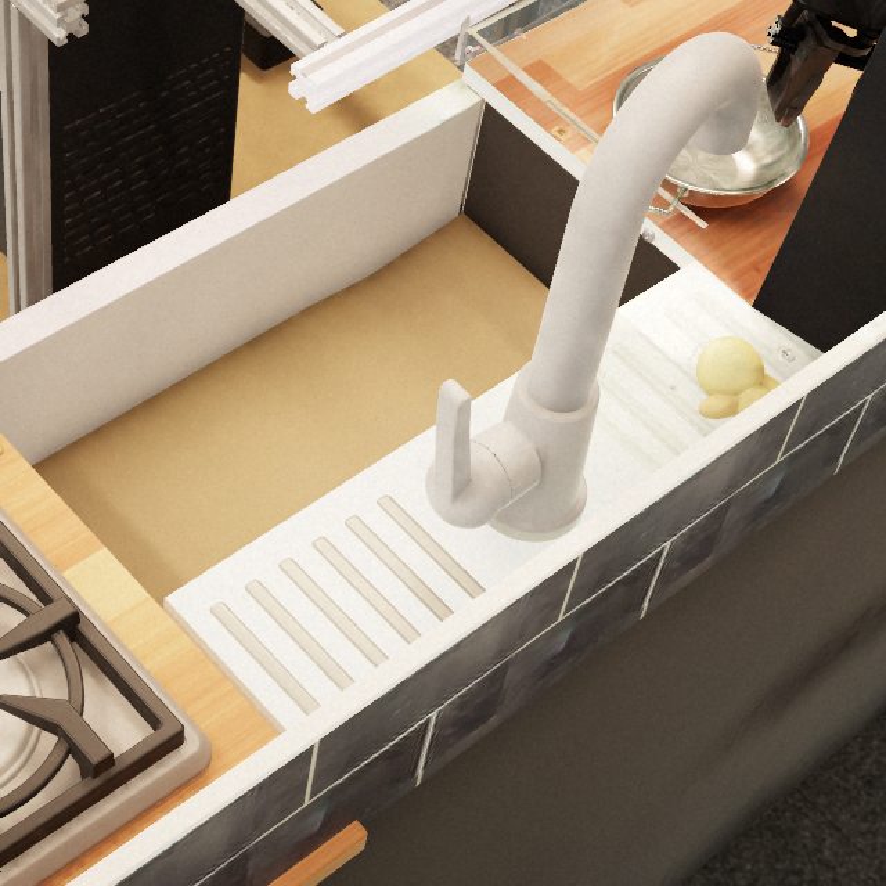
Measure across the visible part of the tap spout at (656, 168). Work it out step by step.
Real size ≈ 15.9 cm
Endpoints: (526, 381), (737, 37)
Size in pixels = √((737 - 526)² + (381 - 37)²) = 404 px
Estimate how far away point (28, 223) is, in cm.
122.6
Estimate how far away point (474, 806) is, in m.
0.904
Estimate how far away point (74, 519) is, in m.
0.859
